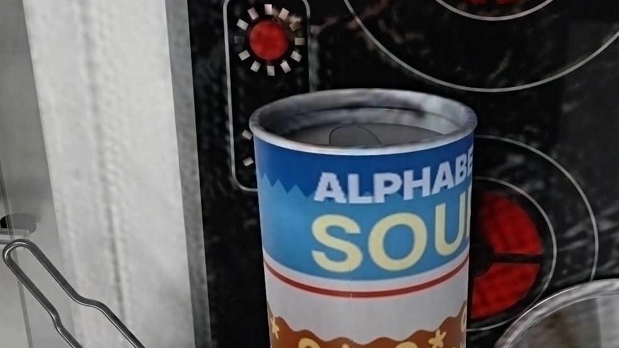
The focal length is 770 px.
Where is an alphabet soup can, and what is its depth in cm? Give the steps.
Pixel: (393, 317)
Opposite edges: (262, 247), (469, 247)
Apparent size = 469 − 262 = 207 px
Real size ≈ 6.0 cm
Distance = focal length × real size ÷ apparent size = 770 × 6.0 ÷ 207 = 22.3 cm
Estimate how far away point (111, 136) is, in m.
0.266
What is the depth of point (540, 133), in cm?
26.1
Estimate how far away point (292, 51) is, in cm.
25.0
